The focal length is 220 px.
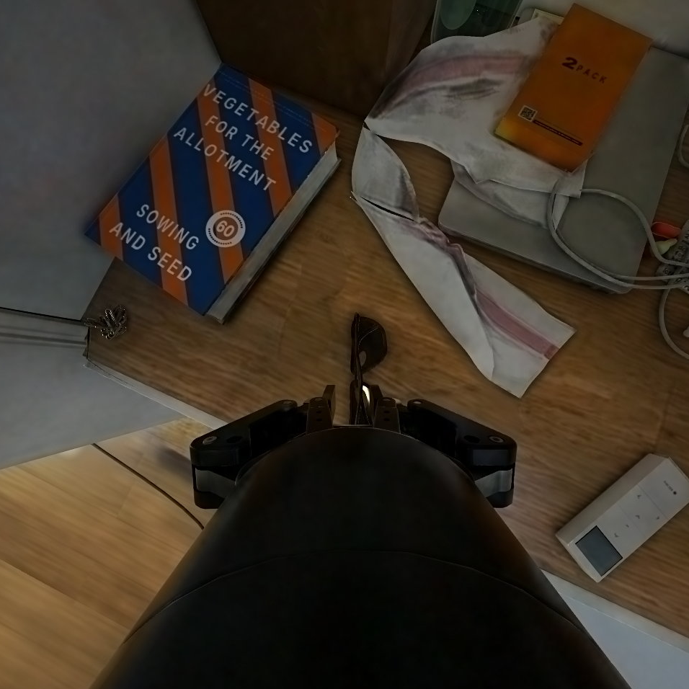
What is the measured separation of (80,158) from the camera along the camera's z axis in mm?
212

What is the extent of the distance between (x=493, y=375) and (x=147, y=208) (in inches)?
15.53

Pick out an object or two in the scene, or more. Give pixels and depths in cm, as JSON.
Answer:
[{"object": "paper clips", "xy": [113, 325], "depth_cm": 25.1}, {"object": "orange box", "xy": [588, 95], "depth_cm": 22.2}, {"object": "sunglasses", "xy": [373, 339], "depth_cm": 23.9}, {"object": "book", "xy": [248, 140], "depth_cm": 22.9}, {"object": "tangled white cables", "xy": [558, 238], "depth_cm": 21.8}, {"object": "crumpled white sheet", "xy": [497, 331], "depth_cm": 21.9}]

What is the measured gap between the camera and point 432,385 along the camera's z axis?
0.23 meters

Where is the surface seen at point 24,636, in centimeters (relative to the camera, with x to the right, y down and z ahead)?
(-127.8, 117.4, 92.1)

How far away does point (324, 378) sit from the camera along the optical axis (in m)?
0.24

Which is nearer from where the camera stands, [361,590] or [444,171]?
[361,590]

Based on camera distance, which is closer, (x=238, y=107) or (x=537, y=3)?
(x=238, y=107)

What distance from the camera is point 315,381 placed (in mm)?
239

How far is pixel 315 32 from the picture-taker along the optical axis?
0.21 metres

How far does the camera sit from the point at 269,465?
0.151ft

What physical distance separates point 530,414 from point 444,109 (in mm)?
337

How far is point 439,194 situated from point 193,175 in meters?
0.27

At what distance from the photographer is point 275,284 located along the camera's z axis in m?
0.25

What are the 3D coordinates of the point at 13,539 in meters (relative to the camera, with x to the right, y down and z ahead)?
(-1.383, 0.817, 0.966)

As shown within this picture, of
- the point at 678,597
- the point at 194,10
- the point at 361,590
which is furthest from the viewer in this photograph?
the point at 194,10

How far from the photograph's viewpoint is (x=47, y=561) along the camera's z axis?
94.9 centimetres

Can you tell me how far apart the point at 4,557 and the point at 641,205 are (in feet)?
7.05
